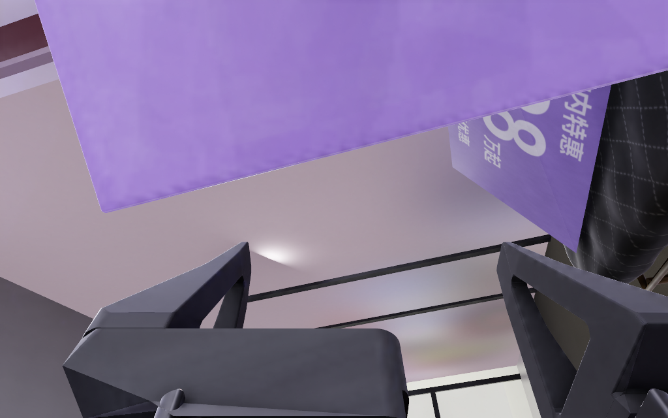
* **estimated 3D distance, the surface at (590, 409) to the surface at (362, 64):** 15.4 cm.
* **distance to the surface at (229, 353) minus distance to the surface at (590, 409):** -2.6 cm.
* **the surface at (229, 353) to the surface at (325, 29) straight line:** 15.5 cm.
